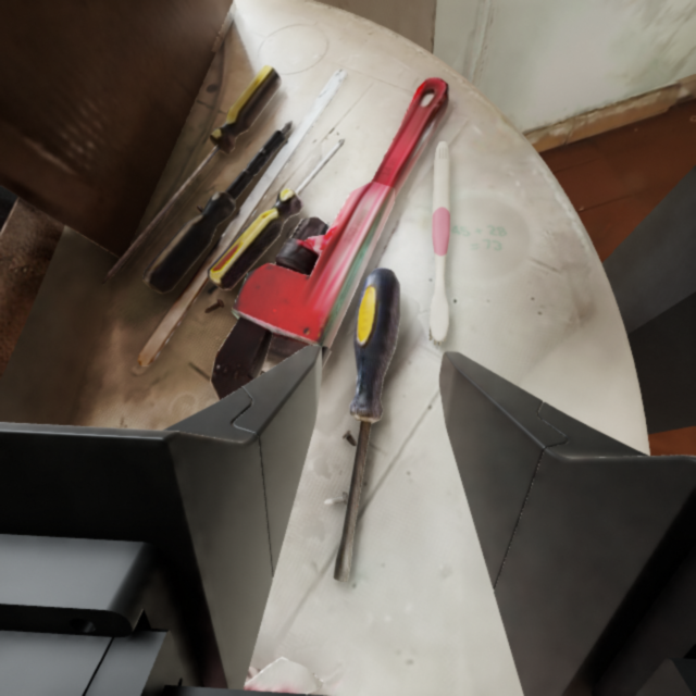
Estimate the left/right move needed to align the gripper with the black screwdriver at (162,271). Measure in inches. 5.6 in left
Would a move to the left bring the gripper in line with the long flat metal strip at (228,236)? yep
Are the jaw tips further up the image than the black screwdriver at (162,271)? nope
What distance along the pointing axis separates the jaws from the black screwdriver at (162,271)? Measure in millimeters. 152 mm
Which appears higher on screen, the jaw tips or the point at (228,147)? the point at (228,147)
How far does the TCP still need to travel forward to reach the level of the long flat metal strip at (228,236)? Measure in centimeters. 19.3 cm
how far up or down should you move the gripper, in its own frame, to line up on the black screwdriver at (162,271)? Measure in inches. 0.7 in down
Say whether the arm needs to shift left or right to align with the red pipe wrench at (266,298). left
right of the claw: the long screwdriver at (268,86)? nope
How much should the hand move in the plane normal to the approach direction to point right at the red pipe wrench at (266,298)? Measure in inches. 2.6 in left, 1.0 in down
